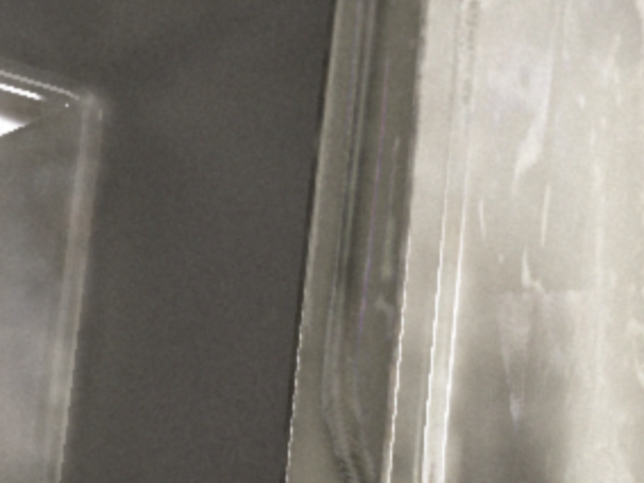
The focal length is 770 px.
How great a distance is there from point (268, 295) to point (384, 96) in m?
0.105

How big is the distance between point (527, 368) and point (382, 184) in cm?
7.3

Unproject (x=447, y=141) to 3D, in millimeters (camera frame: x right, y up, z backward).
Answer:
(35, 27, -224)

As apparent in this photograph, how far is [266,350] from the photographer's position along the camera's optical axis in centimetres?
30.7

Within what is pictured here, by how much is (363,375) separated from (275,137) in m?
0.133

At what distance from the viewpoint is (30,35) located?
41.0 cm

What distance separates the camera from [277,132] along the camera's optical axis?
1.079ft

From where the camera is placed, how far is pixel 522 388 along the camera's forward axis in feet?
0.779

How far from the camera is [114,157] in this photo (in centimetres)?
44.9

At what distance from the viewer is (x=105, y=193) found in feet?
1.468

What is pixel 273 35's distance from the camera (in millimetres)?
341

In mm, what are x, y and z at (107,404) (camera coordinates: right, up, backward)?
(-117, -89, -406)

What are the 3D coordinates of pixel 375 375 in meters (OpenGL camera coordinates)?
(0.016, -0.042, -0.234)

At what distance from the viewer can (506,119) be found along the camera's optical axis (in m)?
0.235

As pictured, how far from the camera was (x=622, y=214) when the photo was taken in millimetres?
275
